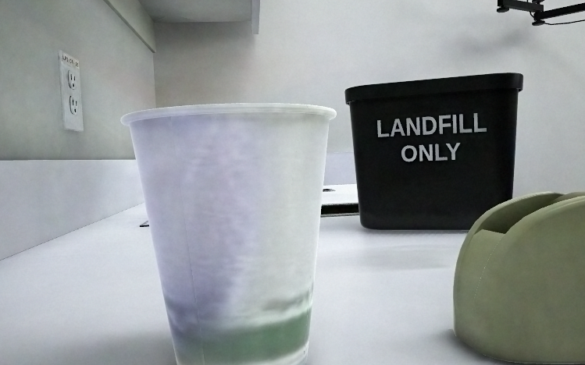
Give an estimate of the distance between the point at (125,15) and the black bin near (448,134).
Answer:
82.5 cm
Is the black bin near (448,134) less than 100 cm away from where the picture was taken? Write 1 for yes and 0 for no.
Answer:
1
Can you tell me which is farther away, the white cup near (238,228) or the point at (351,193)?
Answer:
The point at (351,193)
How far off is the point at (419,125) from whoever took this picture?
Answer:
50.0 cm
